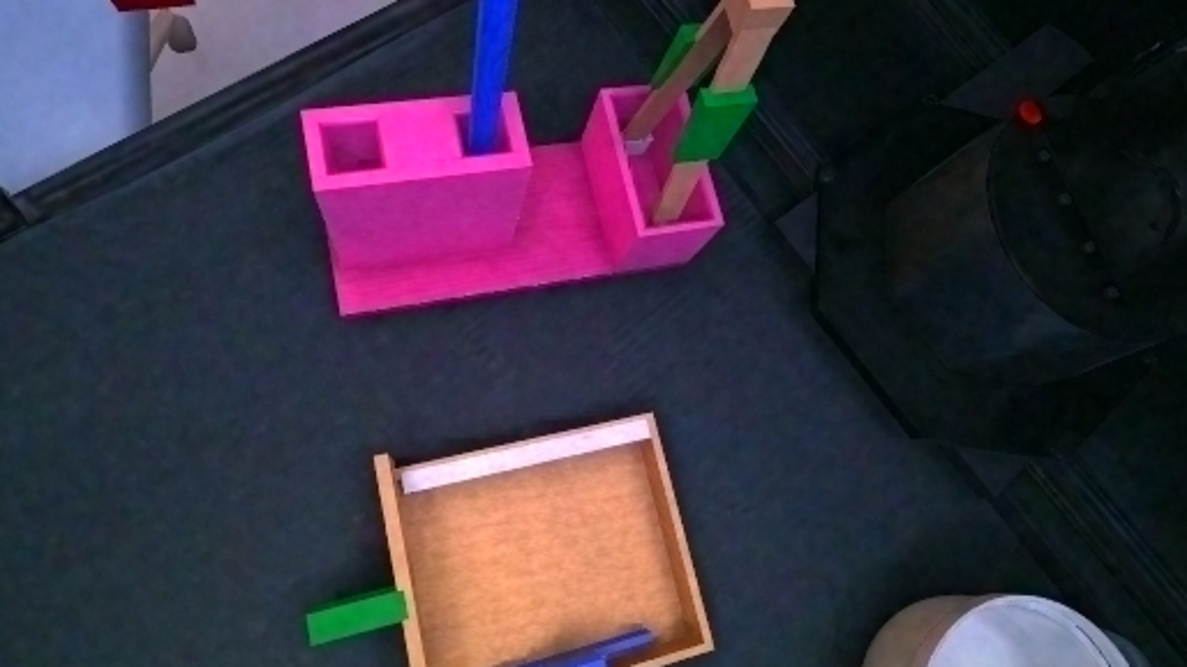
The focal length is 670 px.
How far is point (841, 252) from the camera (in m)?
0.365
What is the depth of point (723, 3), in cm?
23.3
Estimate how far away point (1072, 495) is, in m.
0.367
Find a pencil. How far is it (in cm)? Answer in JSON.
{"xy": [481, 132], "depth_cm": 26.0}
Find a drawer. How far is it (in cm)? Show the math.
Position in the image: (555, 605)
Endpoints: (309, 636), (685, 538)
Size in pixels = √((685 − 309)² + (636 − 538)²) = 389 px
Physical size ≈ 16.8 cm
Depth = focal length × physical size ÷ size in pixels = 670 × 16.8 ÷ 389 = 28.9 cm
